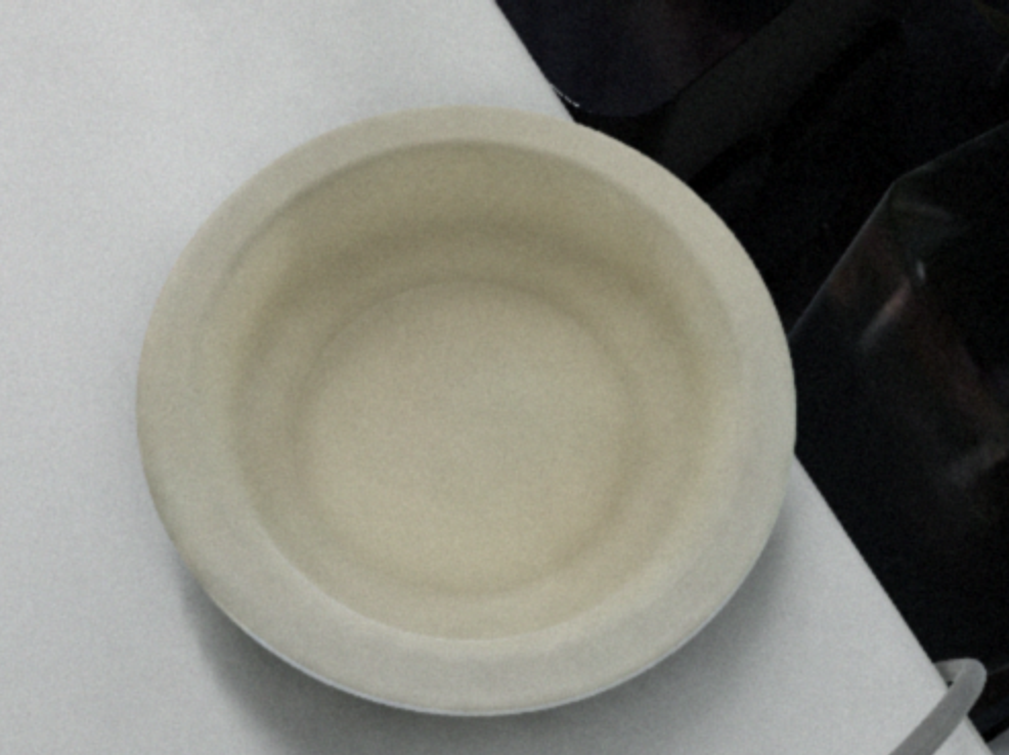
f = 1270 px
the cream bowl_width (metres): 0.16
